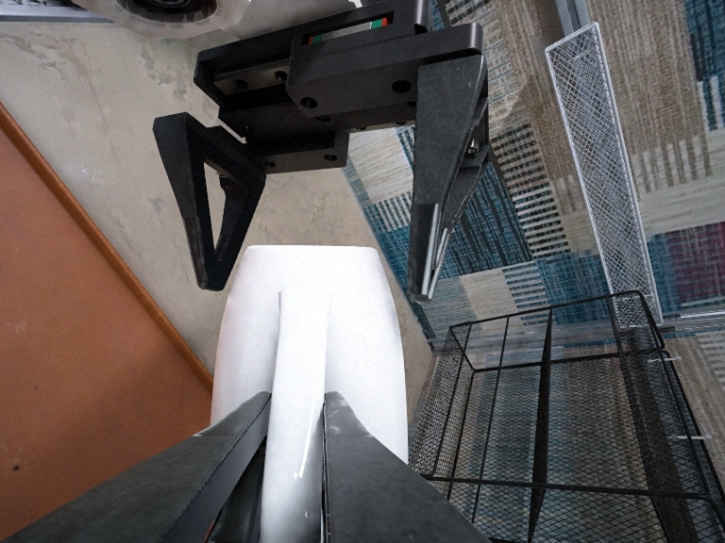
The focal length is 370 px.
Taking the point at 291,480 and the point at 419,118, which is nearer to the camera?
the point at 291,480

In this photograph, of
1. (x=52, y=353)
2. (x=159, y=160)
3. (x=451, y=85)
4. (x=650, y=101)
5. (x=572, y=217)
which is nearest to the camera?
(x=451, y=85)

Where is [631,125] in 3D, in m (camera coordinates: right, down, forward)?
(0.388, -0.213, 0.573)

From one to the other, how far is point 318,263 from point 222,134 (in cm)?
9.3

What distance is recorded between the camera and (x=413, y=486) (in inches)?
2.21

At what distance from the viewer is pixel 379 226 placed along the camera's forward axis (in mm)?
805

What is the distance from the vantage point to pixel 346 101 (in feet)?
0.459

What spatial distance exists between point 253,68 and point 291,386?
0.129 m

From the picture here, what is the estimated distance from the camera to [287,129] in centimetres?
17.6

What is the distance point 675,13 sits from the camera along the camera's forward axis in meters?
0.500

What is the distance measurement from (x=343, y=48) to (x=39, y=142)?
0.996 ft

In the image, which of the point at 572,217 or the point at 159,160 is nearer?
the point at 159,160

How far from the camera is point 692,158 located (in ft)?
1.868

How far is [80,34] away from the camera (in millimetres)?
331

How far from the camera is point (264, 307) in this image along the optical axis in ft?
0.404

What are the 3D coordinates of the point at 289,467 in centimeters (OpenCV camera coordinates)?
(-1.9, 4.9, 9.0)

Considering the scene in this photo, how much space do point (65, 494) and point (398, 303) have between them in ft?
1.930
